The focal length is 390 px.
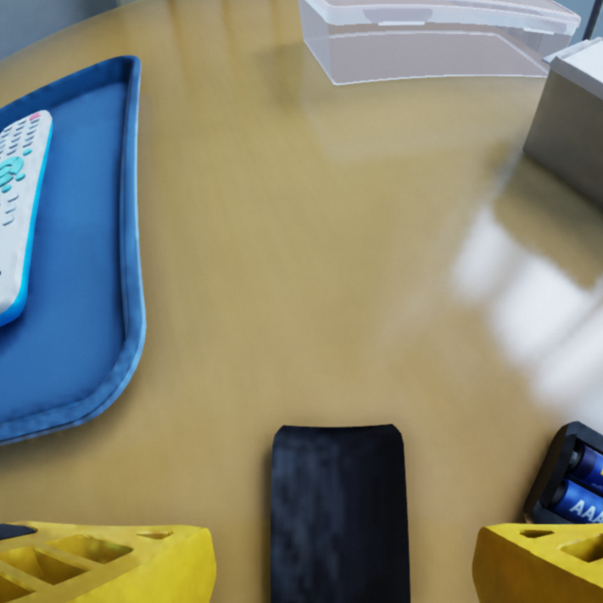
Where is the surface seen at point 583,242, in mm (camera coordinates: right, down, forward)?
(124, -25, 138)

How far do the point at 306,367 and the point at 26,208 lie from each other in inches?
5.54

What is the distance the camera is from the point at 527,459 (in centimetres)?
9.9

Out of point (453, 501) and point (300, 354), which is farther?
point (300, 354)

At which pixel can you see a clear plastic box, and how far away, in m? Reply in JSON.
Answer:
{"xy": [485, 13], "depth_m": 0.165}

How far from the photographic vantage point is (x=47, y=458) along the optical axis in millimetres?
109

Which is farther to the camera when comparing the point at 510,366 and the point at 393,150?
the point at 393,150

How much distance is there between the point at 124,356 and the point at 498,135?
7.99 inches

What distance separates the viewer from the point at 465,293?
13.0cm

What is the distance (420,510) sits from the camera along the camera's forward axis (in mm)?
96

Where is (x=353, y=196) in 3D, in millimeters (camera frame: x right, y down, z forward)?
(21, -44, 157)

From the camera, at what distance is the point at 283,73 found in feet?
0.715

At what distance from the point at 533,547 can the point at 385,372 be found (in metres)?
0.076

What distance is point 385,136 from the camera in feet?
0.581

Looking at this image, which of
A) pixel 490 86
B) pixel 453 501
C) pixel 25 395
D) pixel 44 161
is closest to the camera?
pixel 453 501

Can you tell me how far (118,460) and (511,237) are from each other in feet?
0.551

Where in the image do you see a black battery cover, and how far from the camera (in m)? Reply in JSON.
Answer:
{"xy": [362, 515], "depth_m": 0.095}

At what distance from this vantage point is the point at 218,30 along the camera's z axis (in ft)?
0.892

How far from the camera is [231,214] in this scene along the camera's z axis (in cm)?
15.6
